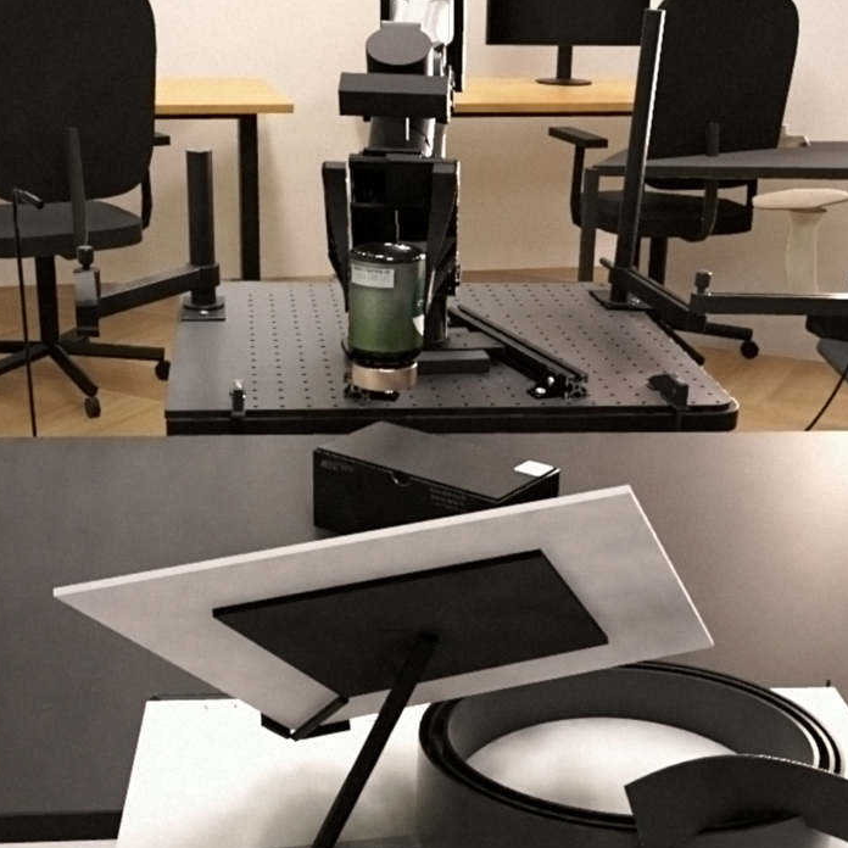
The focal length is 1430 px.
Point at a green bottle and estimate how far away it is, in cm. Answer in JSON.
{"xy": [372, 289], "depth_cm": 116.8}
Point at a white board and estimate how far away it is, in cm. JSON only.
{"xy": [654, 623], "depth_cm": 70.3}
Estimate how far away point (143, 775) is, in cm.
77.5
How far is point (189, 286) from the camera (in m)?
1.935
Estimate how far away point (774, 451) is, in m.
1.534
